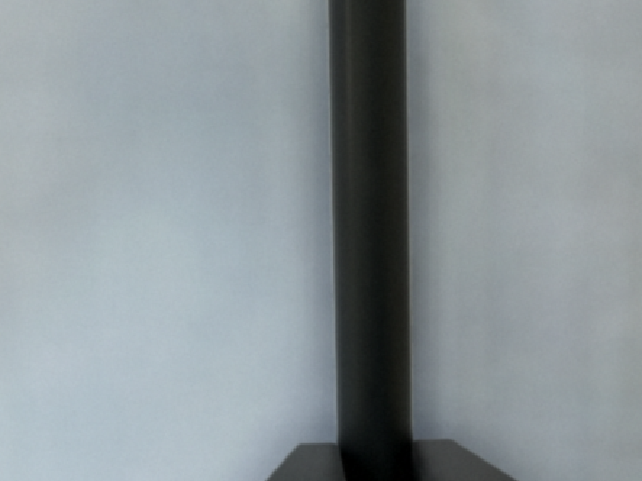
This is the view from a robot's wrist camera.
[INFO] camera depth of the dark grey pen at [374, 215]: 10.0 cm.
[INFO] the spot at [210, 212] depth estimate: 12.1 cm.
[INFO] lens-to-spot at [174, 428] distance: 12.3 cm.
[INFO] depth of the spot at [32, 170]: 12.0 cm.
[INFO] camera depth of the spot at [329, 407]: 12.4 cm.
